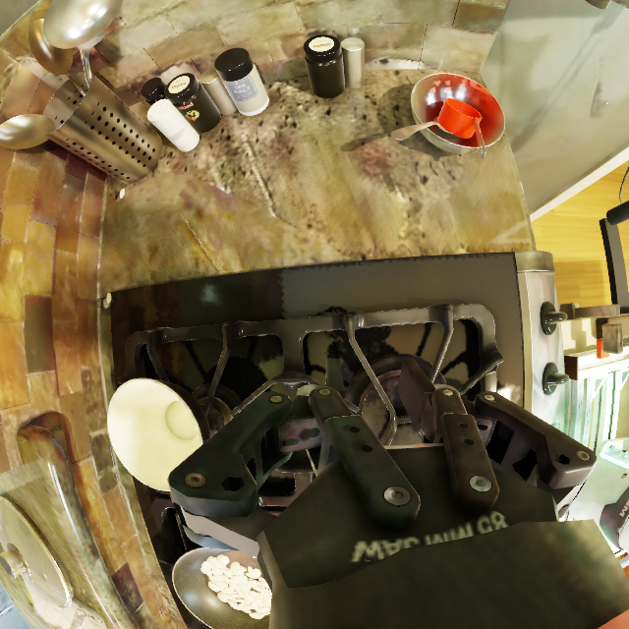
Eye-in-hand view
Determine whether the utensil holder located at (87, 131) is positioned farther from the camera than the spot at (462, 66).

No

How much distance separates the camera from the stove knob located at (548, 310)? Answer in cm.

Roughly 33.7 cm.

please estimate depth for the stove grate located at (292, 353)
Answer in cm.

33.8 cm, roughly.

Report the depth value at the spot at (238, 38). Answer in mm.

Close to 292 mm.

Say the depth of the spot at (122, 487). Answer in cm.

Roughly 39.8 cm.

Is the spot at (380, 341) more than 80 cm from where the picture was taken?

No

